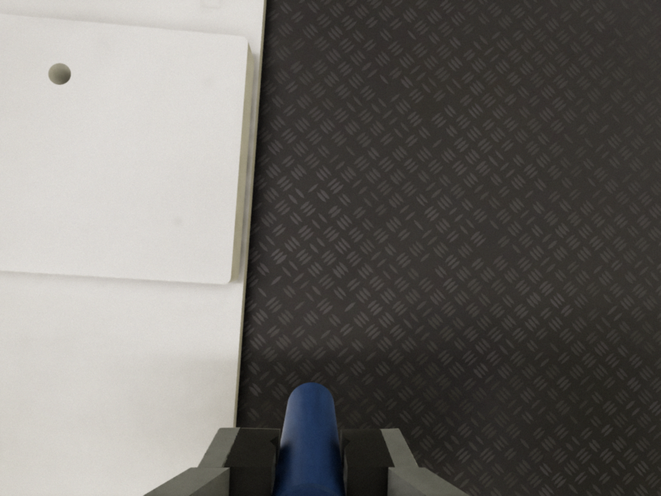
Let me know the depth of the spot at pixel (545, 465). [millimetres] approx. 159 millimetres
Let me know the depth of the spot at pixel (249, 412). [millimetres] approx. 154 millimetres
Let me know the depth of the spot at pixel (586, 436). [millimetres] approx. 161 millimetres
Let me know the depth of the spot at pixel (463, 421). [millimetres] approx. 158 millimetres
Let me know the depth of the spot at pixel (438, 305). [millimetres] approx. 159 millimetres
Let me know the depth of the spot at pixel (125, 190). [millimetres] approx. 133 millimetres
